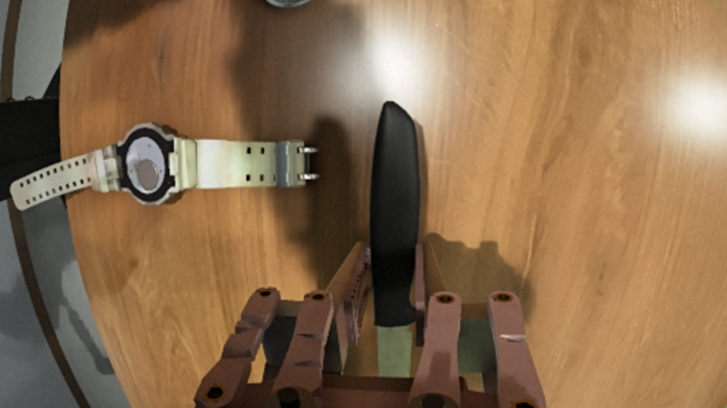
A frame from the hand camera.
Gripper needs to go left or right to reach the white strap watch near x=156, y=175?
left
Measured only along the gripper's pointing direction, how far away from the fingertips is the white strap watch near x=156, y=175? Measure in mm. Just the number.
15
